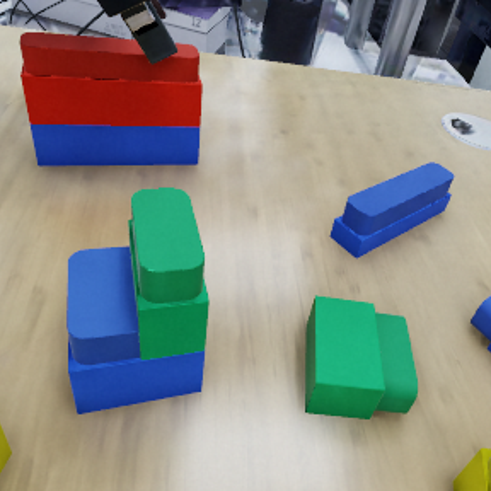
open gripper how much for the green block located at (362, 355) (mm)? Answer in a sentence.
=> A grasp on the green block located at (362, 355) requires a jaw opening of about 62 millimeters.
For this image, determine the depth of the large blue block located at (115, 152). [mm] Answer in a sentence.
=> Relative to the camera, the large blue block located at (115, 152) sits at a depth of 409 millimeters.
